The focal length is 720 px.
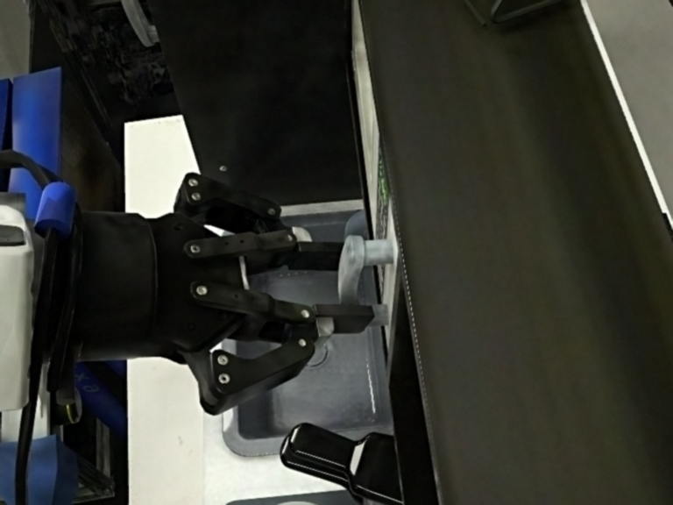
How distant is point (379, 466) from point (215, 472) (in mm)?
180

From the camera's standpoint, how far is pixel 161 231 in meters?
0.382

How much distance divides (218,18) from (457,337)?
369 millimetres

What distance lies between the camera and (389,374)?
0.452m

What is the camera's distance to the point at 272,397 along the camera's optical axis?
0.748 meters

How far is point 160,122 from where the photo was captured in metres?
1.543

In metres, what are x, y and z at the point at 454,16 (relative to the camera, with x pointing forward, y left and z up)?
(0.410, -0.067, 0.135)

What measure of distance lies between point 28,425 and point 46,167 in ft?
3.666

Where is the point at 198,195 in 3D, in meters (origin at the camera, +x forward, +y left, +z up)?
(0.402, 0.077, 0.032)

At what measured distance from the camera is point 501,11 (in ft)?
1.347

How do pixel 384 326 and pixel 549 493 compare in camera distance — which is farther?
pixel 384 326

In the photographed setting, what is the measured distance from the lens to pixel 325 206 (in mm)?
793

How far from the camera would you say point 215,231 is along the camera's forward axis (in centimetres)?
78.0

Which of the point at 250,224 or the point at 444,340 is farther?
the point at 250,224

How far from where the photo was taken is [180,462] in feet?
3.849

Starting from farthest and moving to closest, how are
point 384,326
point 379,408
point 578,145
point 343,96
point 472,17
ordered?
point 379,408
point 343,96
point 384,326
point 472,17
point 578,145

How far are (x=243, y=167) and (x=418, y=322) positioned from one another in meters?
0.452
